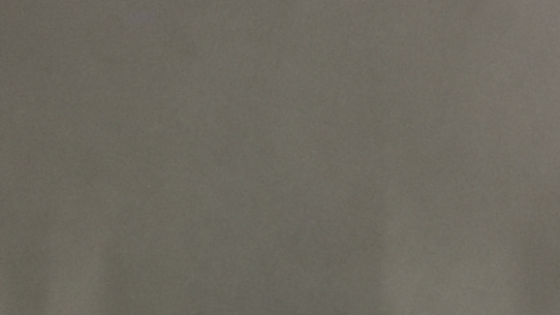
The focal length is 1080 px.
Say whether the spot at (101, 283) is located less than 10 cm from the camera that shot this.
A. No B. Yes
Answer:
A
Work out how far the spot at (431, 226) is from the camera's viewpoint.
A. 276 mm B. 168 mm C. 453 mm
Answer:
B
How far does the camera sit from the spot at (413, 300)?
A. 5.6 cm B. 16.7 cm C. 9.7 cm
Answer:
B
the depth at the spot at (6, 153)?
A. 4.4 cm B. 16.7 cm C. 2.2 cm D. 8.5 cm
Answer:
B
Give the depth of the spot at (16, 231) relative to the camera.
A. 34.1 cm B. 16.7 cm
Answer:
B
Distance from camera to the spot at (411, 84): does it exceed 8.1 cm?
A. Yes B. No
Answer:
A
